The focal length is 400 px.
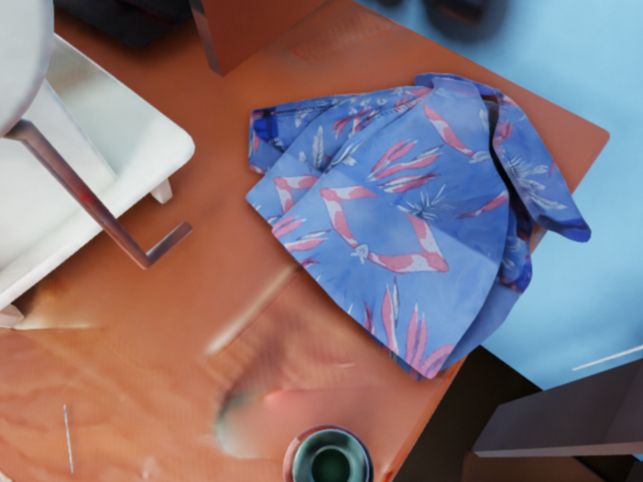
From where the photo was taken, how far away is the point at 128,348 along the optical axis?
24.8 cm

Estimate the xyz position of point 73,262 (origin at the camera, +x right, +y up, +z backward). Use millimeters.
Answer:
(-169, -16, -279)

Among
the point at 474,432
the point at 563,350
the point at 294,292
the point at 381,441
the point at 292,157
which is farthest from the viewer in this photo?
the point at 474,432

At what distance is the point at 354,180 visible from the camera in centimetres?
29.2

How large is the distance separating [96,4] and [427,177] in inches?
13.01

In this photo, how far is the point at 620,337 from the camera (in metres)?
0.61

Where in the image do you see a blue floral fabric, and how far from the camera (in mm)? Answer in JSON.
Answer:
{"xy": [396, 248], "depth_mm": 264}

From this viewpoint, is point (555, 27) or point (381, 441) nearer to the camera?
point (381, 441)

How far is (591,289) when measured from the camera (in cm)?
58.6

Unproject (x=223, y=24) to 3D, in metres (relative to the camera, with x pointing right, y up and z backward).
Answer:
(-0.077, 0.170, -0.336)

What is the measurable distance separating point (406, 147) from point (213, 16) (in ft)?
0.58

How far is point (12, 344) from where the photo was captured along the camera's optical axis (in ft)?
0.82

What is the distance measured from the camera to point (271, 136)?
12.89 inches

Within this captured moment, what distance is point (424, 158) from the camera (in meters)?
0.30

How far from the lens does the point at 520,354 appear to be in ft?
2.78

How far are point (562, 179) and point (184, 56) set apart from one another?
13.17 inches

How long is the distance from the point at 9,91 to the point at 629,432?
54.5cm

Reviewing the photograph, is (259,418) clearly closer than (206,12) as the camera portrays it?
Yes
